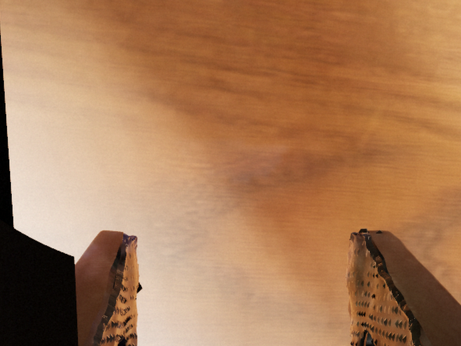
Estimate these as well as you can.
What is the distance that the fingertips are from the spot at (62, 33)? (in cm) Round it.
around 13 centimeters

from the fingertips, is the spot at (40, 201) under 7 centimeters away
no

